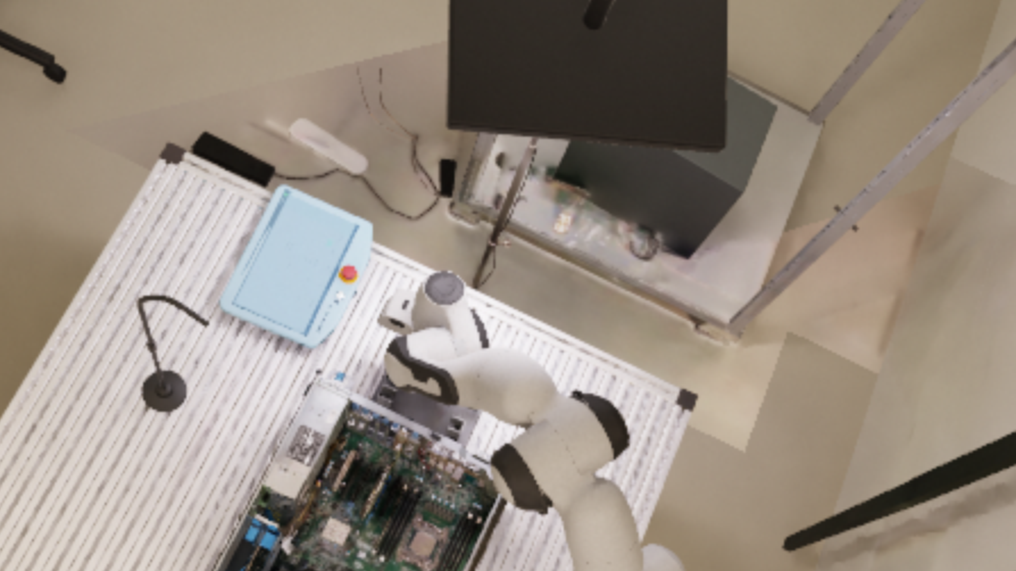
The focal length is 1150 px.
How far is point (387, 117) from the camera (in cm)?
321.9
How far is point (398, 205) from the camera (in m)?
3.16
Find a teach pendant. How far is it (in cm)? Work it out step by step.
Position in the image: (296, 303)
Endpoints: (247, 245), (356, 293)
Size in pixels = √((356 - 247)² + (293 - 245)²) = 119 px
Actual size ≈ 23.2 cm
Distance = focal length · actual size / size in pixels = 1150 · 23.2 / 119 = 224.2 cm
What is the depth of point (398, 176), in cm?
317.9
